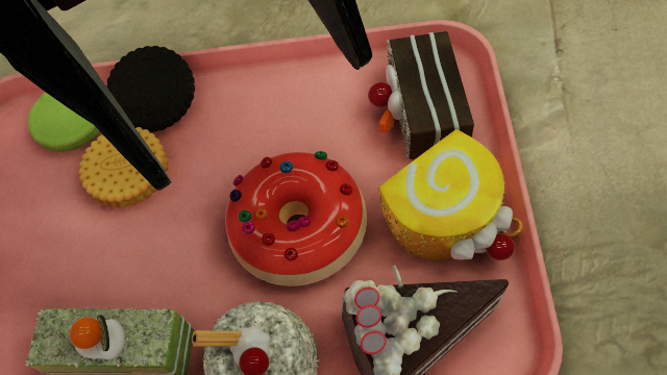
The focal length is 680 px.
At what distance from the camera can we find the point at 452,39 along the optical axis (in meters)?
0.394

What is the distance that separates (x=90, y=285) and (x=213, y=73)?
142 mm

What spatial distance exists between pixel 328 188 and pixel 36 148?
7.19 inches

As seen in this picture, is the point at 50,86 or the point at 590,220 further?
the point at 590,220

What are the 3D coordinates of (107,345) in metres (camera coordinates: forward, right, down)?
(0.287, -0.095, 0.066)

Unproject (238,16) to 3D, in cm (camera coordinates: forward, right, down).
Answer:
(43.4, -6.1, -10.9)

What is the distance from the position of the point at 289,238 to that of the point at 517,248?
111 millimetres

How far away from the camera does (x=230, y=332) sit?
28.7 cm

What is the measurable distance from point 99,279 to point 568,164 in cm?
25.0

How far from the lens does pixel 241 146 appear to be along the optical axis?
38.0 centimetres

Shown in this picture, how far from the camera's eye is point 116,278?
13.71 inches

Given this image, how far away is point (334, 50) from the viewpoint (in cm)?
40.1

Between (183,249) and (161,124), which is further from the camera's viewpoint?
(161,124)

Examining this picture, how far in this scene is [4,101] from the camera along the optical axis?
1.351 ft

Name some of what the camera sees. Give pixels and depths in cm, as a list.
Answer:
- dark striped chocolate cake (413,83): 35.8 cm
- round red pastry (252,195): 33.3 cm
- brown chocolate cake slice (443,318): 29.2 cm
- yellow dessert (438,199): 31.7 cm

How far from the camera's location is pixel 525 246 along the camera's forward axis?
1.070ft

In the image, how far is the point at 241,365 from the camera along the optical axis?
27.8 centimetres
